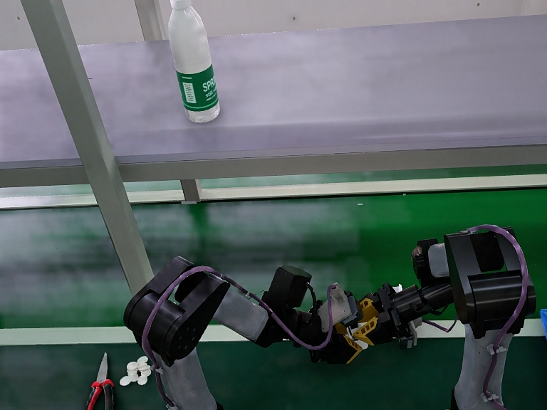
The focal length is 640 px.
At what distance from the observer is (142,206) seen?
1.663 meters

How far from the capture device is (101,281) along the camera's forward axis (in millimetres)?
1477

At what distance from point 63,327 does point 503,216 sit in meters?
1.026

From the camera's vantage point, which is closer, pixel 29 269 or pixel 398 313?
pixel 398 313

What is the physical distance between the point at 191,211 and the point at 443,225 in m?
0.621

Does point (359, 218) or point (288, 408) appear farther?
point (359, 218)

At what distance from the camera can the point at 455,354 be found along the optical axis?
4.044 ft

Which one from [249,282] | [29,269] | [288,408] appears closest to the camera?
[288,408]

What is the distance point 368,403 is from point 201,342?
14.13 inches

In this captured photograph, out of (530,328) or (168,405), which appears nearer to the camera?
(168,405)

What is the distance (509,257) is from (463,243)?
6.2 cm

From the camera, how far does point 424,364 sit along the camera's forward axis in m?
1.222

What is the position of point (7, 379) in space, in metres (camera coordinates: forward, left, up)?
(1.292, 0.536, -0.351)

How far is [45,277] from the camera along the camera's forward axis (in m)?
1.505

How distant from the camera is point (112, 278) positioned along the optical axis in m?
1.481

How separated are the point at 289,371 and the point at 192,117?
0.524m

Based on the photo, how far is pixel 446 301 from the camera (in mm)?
1131

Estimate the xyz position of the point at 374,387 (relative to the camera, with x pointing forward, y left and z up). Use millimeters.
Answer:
(1196, -189, -341)

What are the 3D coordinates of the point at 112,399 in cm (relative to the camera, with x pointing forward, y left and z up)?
(122.0, 30.6, -37.1)

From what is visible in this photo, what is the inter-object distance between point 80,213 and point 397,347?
886 millimetres

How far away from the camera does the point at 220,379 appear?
1.242 m

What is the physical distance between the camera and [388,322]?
115.3cm

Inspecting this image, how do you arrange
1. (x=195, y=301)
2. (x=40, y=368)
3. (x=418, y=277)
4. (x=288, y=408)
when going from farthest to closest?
(x=40, y=368), (x=288, y=408), (x=418, y=277), (x=195, y=301)
